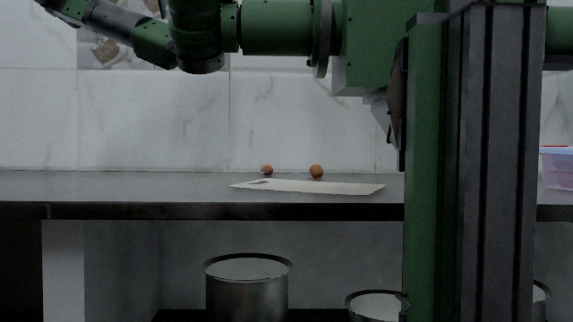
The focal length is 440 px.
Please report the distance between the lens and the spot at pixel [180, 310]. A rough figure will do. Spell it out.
fifty-three inches
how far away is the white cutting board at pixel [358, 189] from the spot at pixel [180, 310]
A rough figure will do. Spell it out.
thirty inches
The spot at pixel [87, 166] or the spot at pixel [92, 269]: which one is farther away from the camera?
the spot at pixel [87, 166]
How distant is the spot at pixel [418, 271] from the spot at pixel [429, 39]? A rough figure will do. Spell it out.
eleven inches
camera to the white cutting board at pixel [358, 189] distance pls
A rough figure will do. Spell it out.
thirty-seven inches
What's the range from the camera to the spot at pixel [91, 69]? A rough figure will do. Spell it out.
fifty-two inches
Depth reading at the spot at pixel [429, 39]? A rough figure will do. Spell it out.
twenty-one inches
